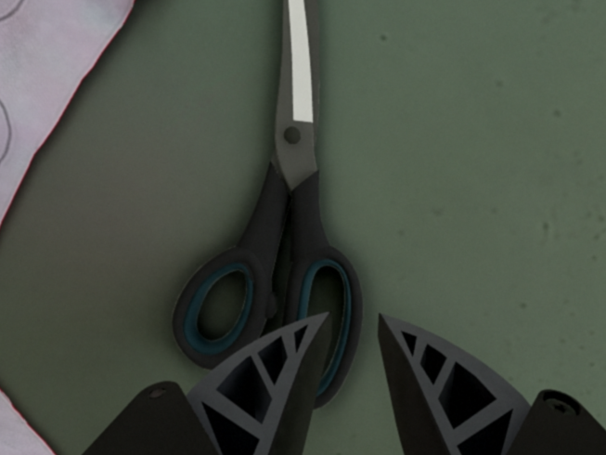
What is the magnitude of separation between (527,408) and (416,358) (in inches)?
1.01

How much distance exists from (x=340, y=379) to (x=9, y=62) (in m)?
0.221

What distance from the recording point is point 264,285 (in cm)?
15.2

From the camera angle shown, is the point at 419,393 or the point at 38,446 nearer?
the point at 419,393

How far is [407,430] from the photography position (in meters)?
0.069

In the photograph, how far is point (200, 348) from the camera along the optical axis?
0.158 meters

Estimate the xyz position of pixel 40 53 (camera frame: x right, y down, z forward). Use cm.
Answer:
(-11.8, -8.1, 17.6)

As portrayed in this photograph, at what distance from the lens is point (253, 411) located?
0.274 feet

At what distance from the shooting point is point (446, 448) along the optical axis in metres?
0.047

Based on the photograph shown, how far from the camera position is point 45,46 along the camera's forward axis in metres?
0.175

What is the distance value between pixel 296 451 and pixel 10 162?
0.196 metres

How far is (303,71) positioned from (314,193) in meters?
0.057

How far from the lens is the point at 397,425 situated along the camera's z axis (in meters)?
0.079

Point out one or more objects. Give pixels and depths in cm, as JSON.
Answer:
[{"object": "black handled scissors", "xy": [274, 209], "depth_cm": 15.2}]

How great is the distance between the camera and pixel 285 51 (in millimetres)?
151

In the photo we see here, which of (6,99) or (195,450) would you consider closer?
(195,450)

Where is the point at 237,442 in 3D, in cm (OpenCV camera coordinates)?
(-1.1, 4.3, 6.0)

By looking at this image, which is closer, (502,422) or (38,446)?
(502,422)
